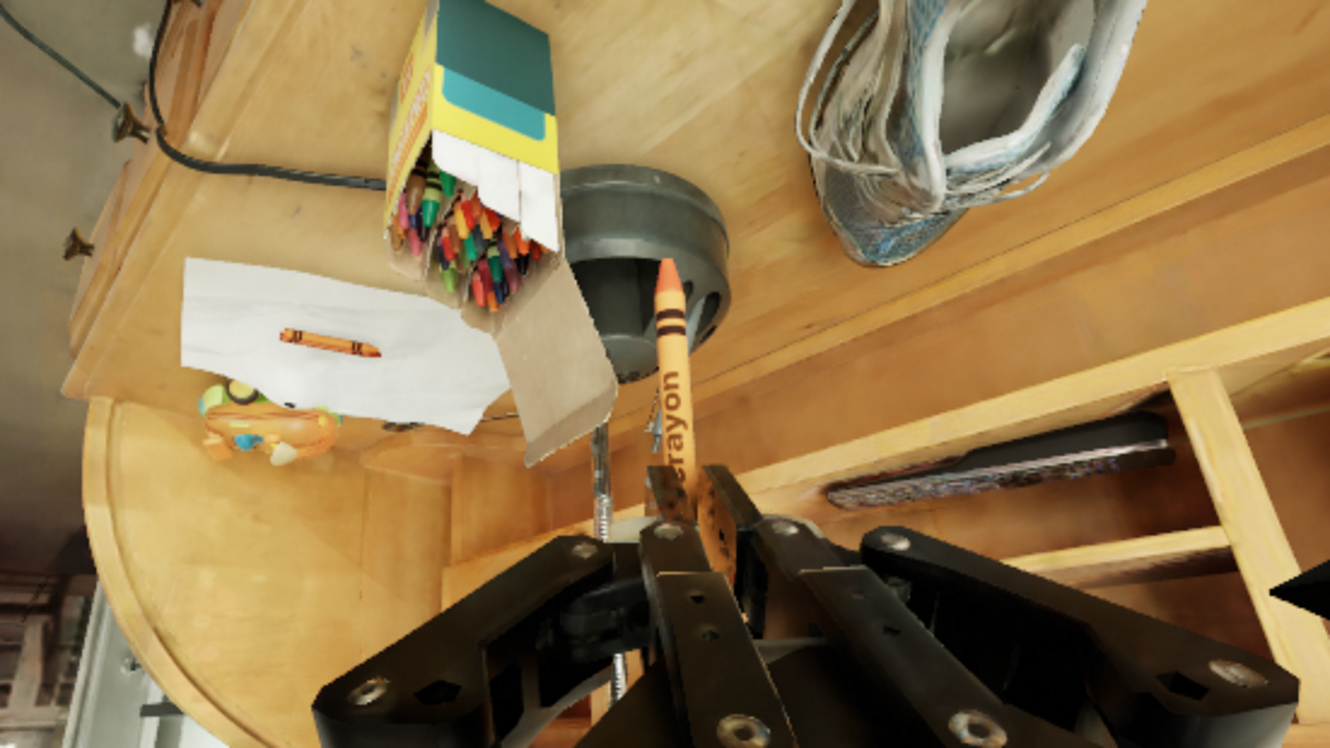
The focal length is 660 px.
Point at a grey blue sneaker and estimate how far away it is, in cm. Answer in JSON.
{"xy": [1002, 34], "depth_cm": 29.9}
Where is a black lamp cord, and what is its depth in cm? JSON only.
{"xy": [370, 182], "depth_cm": 38.0}
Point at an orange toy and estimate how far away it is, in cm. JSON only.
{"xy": [249, 430], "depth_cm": 60.9}
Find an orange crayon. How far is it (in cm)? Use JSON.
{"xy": [672, 418], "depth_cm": 17.4}
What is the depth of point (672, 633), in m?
0.09
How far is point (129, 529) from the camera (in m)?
0.62
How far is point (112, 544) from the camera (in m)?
0.61
